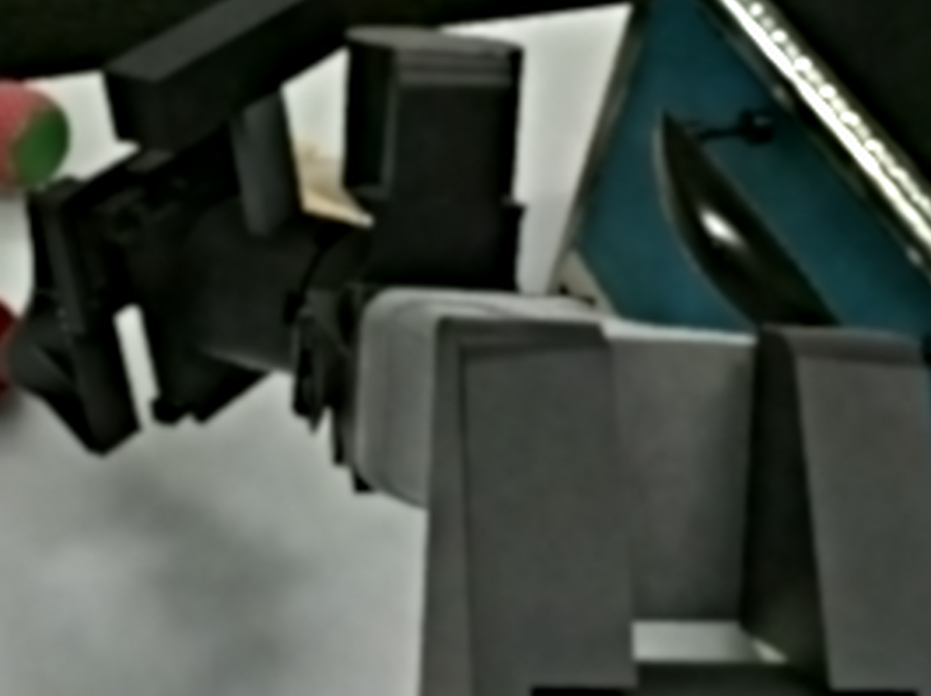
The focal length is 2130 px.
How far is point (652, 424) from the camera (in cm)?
41.6
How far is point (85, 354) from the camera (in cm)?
72.8
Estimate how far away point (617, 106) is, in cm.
85.2
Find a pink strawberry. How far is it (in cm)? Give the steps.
Location: (12, 148)
Edge pixels: (8, 83), (8, 187)
Span in the image = 187 - 83 = 104 px
Physical span ≈ 4.6 cm
Distance from the camera = focal length × physical span / span in the image = 2130 × 4.6 / 104 = 94.2 cm
